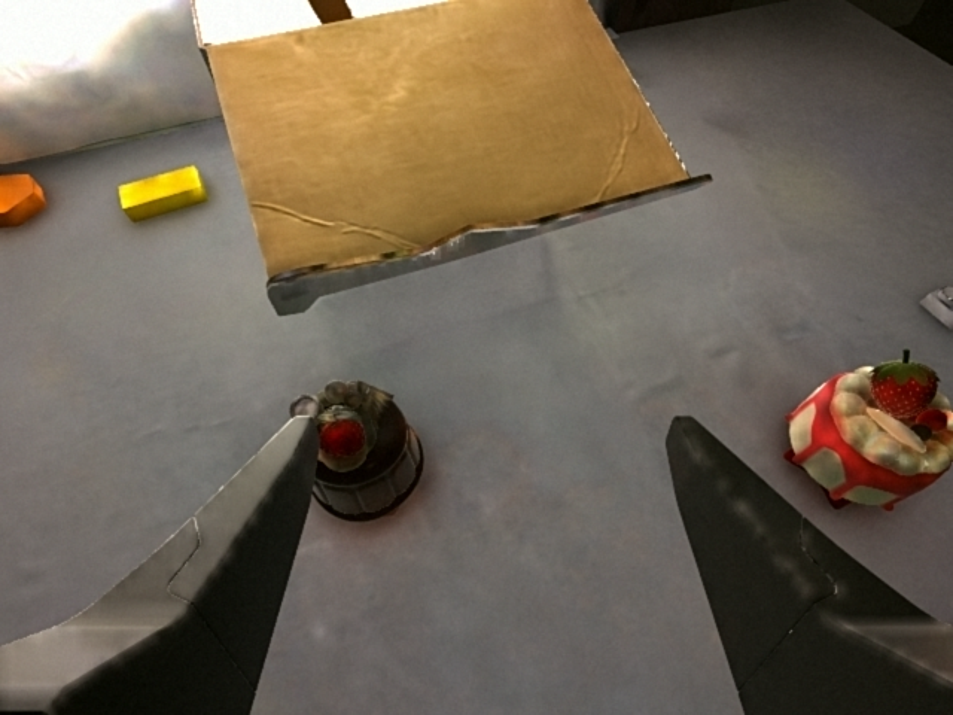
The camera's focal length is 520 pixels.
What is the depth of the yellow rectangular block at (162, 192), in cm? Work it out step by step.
Real span: about 3.2 cm
Endpoints: (157, 175), (168, 212)
Apparent span = sqrt((168 - 157)^2 + (212 - 175)^2) = 39 px
Depth = focal length * real span / apparent span = 520 * 3.2 / 39 = 42.7 cm
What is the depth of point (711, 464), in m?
0.11
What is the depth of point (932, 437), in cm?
24.4
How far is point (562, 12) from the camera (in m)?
0.25
